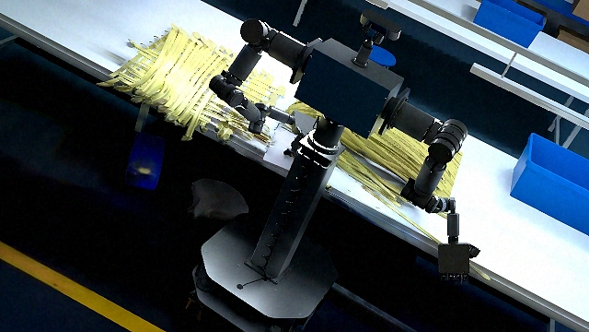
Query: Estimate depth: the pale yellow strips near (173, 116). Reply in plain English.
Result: From where the picture was taken, the pale yellow strips near (173, 116) is about 3.10 meters away.
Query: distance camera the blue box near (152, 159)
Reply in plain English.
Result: The camera is separated from the blue box near (152, 159) by 3.61 meters.
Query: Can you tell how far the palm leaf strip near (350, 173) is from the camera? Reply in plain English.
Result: The range from the camera to the palm leaf strip near (350, 173) is 3.18 meters.
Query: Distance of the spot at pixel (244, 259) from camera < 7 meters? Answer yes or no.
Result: Yes.
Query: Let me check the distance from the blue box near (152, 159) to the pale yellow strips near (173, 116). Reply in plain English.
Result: A straight line from the blue box near (152, 159) to the pale yellow strips near (173, 116) would be 0.58 meters long.
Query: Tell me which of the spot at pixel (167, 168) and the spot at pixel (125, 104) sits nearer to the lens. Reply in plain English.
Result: Of the spot at pixel (167, 168) and the spot at pixel (125, 104), the camera is closer to the spot at pixel (167, 168).
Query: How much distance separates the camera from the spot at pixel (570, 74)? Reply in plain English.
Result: The estimated depth of the spot at pixel (570, 74) from the camera is 2.84 meters.
